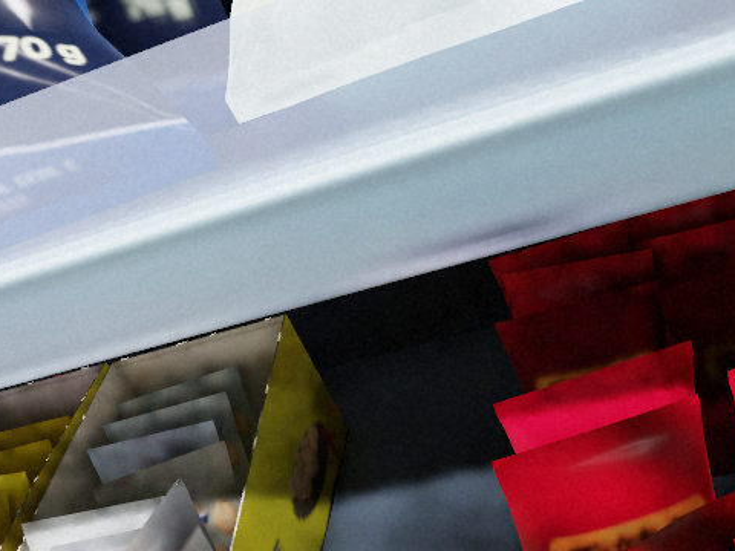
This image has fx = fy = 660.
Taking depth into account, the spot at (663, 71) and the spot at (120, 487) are 442 mm apart.
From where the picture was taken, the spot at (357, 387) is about 638 mm away.
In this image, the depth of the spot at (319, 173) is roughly 147 mm.
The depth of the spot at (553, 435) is 316 mm.
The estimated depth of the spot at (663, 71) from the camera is 127 mm.
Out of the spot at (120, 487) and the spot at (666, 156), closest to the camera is the spot at (666, 156).
